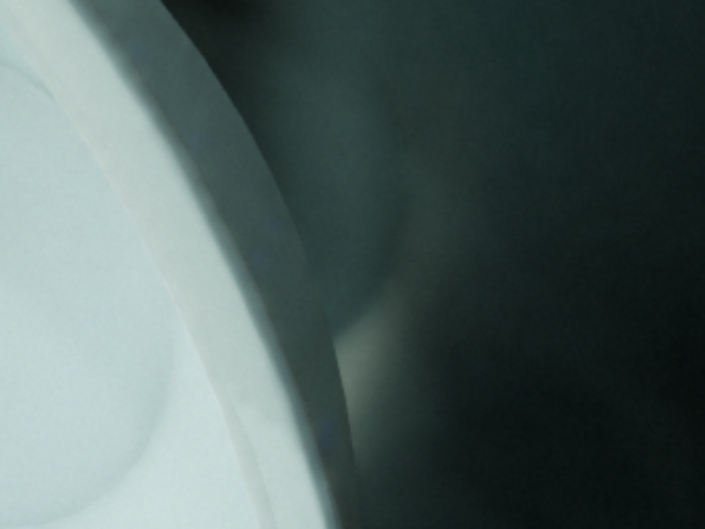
[INFO] nearer the camera, the surface at <279, 86> or the surface at <655, 332>: surface at <655, 332>
[INFO] depth to the surface at <563, 287> (cm): 29
[INFO] the surface at <296, 323> camera depth (cm): 12
[INFO] closest between the surface at <24, 73> and the surface at <430, 226>: surface at <24, 73>
[INFO] spatial distance the surface at <296, 323> to the surface at <279, 86> (cm): 20
[INFO] depth to the surface at <461, 493> (cm): 31
[INFO] straight-line distance the surface at <24, 73> to the surface at <655, 332> (cm): 14
